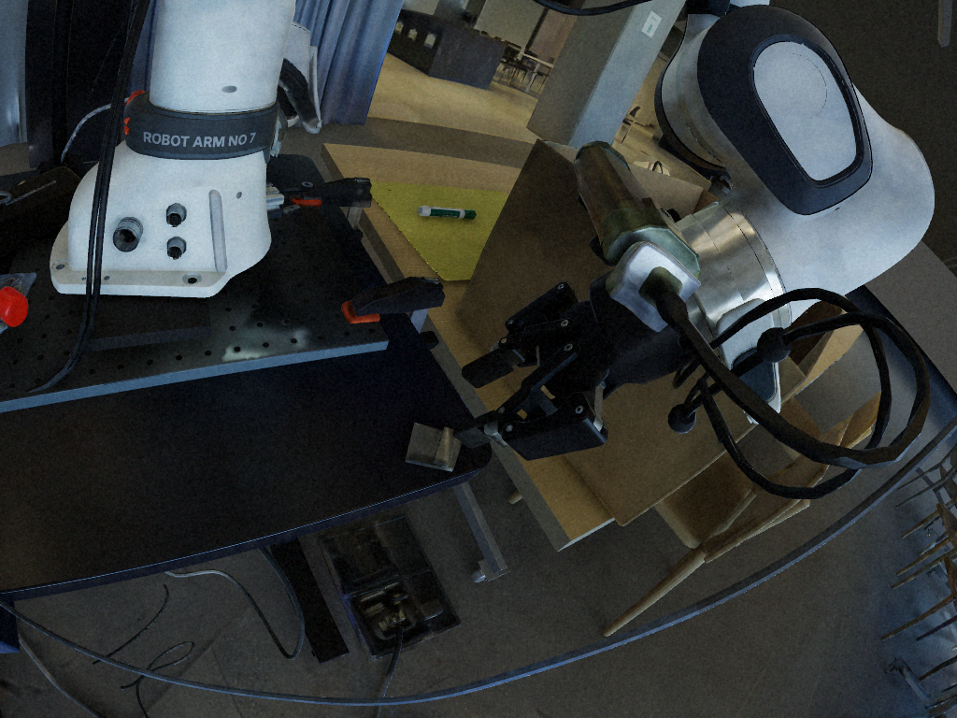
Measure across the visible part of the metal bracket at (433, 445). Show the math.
Physical size ~ 4.2 cm
Endpoints: (409, 440), (458, 451)
Size in the image = sqrt((458 - 409)**2 + (451 - 440)**2) = 50 px
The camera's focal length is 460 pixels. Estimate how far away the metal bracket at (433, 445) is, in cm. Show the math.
Distance = focal length * physical size / size in the image = 460 * 4.2 / 50 = 38.6 cm
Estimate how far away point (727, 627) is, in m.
1.215
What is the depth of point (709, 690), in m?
1.024
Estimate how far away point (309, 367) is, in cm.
37.7
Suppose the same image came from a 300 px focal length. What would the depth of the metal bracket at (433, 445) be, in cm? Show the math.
Distance = focal length * physical size / size in the image = 300 * 4.2 / 50 = 25.2 cm
